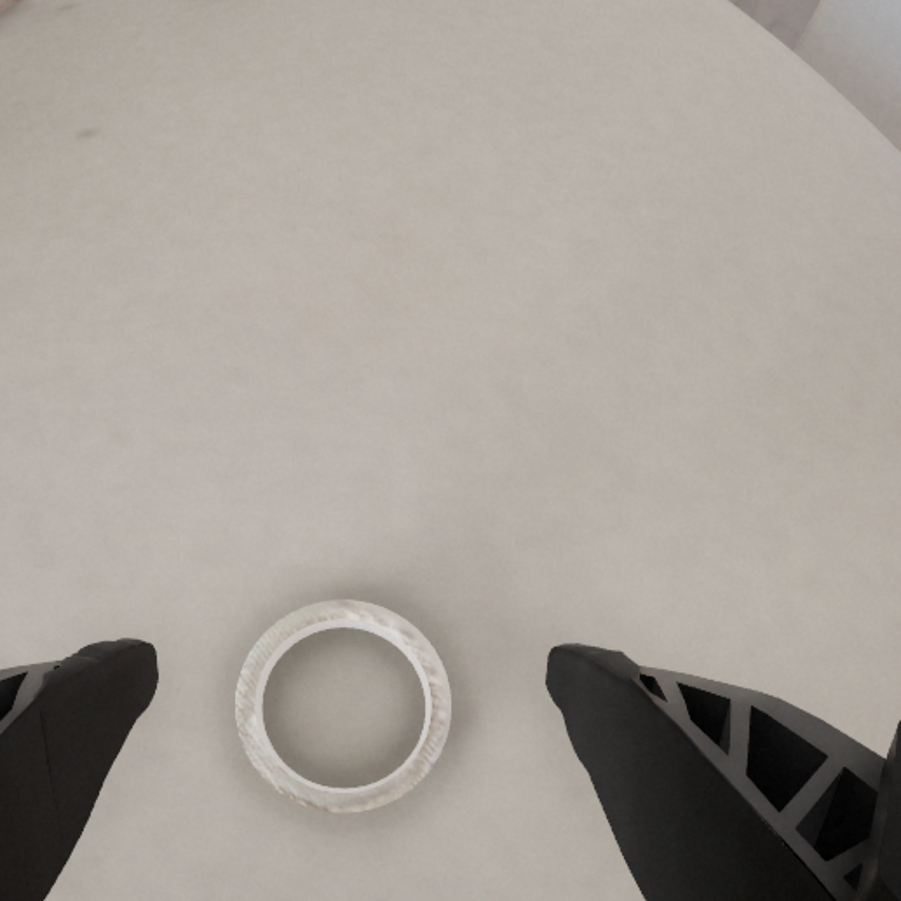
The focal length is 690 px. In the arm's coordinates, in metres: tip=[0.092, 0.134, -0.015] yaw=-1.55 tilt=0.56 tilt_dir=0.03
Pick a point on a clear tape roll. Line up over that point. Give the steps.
Clear tape roll: at (372, 623)
Where the gripper would land: (342, 702)
Gap right in the picture ≈ 0.006 m
Gap up in the picture ≈ 0.017 m
Picture right, in the arm's axes = (cos(yaw), sin(yaw)) = (cos(-1.55), sin(-1.55)) = (0.021, -1.000)
Picture up, in the arm's axes = (-sin(yaw), cos(yaw)) = (1.000, 0.021)
Move = gap right × picture right + gap up × picture up = 0.006 × (0.021, -1.000) + 0.017 × (1.000, 0.021) = (0.017, -0.006) m
Target = tip + move = (0.092, 0.134) + (0.017, -0.006) = (0.109, 0.128) m
Length of the move = √(0.017² + (-0.006)²) = 0.018 m
Lined up before moving (within 0.02 m)? 0.018 < 0.02, so yes
